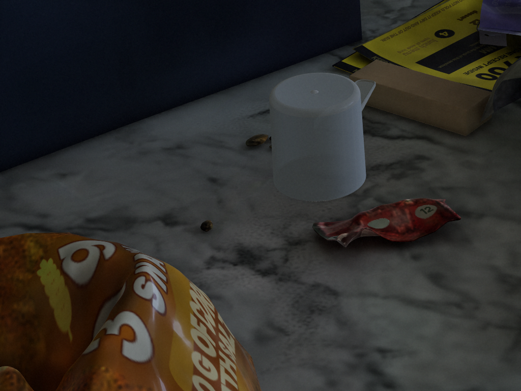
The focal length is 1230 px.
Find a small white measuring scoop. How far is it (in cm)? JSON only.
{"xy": [327, 107], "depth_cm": 56.7}
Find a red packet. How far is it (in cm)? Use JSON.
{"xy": [394, 222], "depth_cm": 55.2}
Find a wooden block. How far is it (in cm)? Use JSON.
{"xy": [403, 100], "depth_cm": 65.0}
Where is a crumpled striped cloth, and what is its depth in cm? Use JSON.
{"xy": [505, 94], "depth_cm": 64.0}
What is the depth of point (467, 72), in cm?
68.8
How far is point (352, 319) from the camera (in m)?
0.508
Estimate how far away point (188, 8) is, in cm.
66.2
